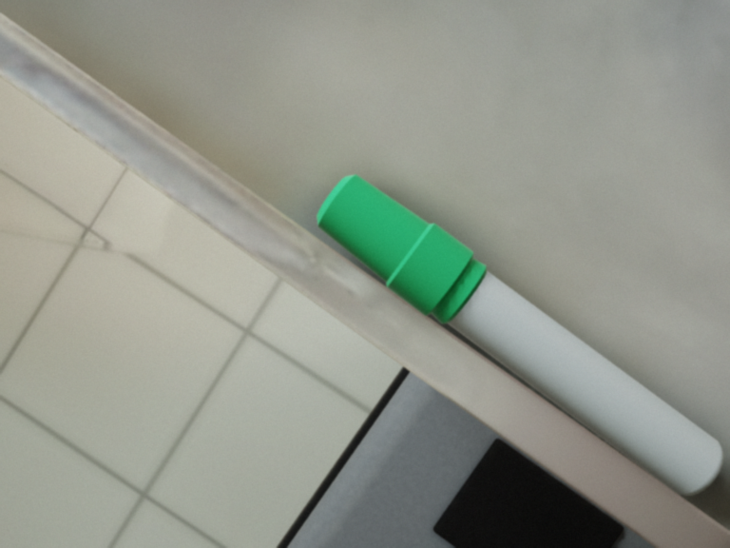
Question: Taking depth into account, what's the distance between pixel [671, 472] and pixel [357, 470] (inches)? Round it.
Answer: Measured point to point, pixel [671, 472] and pixel [357, 470] are 30 in apart.

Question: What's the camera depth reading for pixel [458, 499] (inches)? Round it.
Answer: The camera sees pixel [458, 499] at a depth of 34 in.

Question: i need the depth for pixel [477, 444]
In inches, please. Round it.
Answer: The estimated depth of pixel [477, 444] from the camera is 34 in.

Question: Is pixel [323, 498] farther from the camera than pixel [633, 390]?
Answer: yes

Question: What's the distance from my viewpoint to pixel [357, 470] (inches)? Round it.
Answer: The camera depth at pixel [357, 470] is 35 in.

